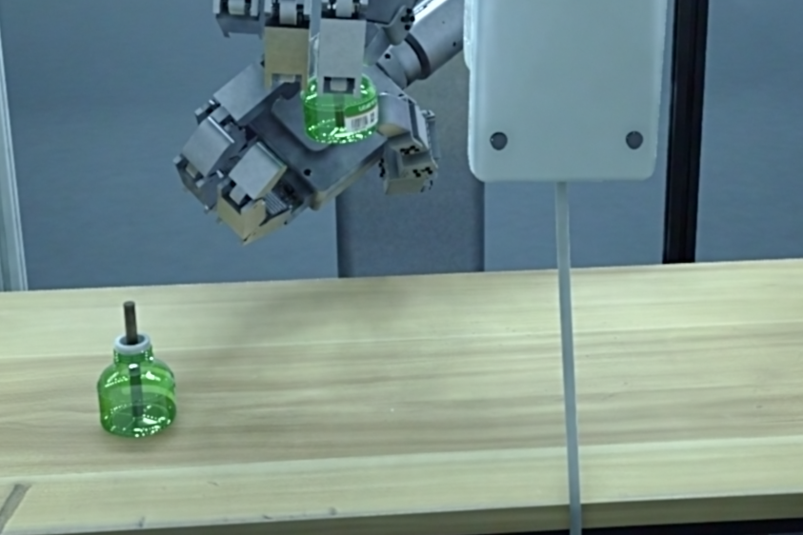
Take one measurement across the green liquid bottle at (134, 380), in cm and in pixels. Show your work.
Real span: about 8.0 cm
Opposite edges: (126, 301), (141, 436)
Span in pixels = sqrt((141 - 126)^2 + (436 - 301)^2) = 136 px
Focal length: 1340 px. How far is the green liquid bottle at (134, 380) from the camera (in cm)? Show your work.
Distance from the camera = focal length * real span / span in pixels = 1340 * 8.0 / 136 = 78.8 cm
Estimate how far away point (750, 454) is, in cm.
76.4
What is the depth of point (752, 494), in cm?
72.6
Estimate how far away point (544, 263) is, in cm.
269.0
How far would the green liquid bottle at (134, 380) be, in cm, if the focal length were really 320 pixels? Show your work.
Distance from the camera = focal length * real span / span in pixels = 320 * 8.0 / 136 = 18.8 cm
